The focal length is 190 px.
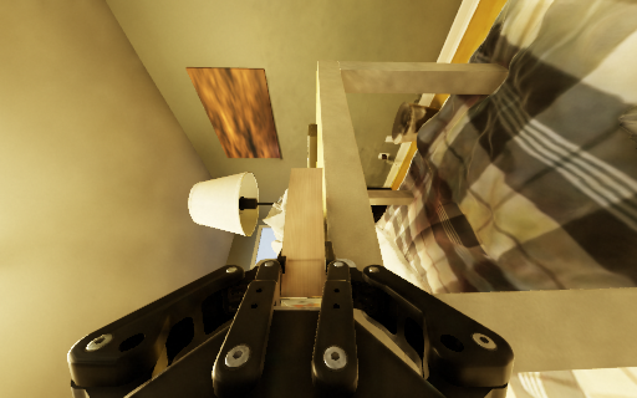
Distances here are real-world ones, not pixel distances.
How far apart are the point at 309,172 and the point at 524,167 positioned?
41.1cm

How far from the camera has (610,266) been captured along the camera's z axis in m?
0.264

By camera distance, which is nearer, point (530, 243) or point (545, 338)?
point (545, 338)

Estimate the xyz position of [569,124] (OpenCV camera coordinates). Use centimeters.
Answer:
(37.6, -11.1, 27.8)

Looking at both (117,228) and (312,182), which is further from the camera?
(117,228)

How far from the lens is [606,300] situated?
154mm

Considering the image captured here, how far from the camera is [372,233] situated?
18.2 cm

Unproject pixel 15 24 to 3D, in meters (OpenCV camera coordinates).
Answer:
(-1.374, -0.793, 0.840)

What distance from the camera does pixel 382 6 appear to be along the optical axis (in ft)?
4.077

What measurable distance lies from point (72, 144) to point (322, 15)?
67.65 inches

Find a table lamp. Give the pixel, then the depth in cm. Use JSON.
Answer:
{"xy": [234, 198], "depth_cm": 56.2}

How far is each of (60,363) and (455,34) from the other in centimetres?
317.4

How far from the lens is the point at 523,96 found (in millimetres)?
340

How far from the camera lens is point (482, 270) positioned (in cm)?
47.9

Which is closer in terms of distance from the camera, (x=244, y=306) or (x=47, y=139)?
(x=244, y=306)

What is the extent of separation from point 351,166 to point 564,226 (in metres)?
0.373

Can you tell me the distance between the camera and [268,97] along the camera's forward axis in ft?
5.422

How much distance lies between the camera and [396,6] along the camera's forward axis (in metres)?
1.244
